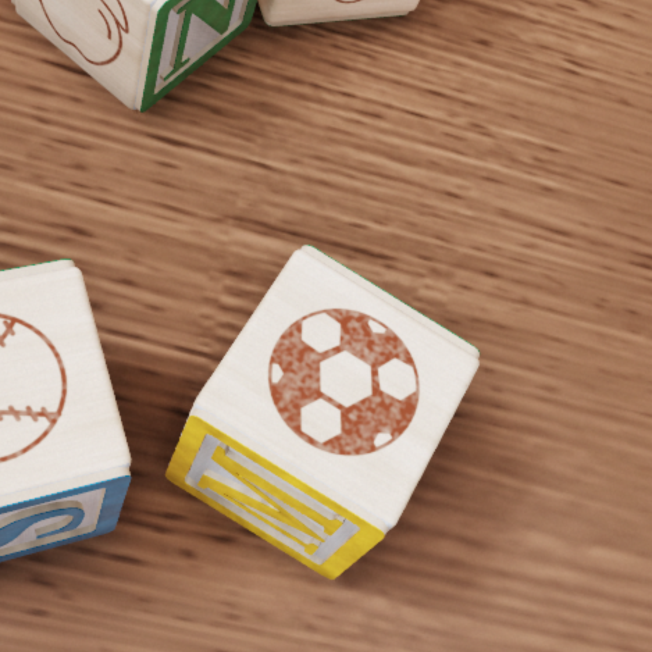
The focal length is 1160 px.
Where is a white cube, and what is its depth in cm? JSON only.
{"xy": [319, 442], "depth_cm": 14.6}
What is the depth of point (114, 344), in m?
0.176
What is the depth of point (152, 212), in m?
0.187
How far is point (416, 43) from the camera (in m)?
0.217
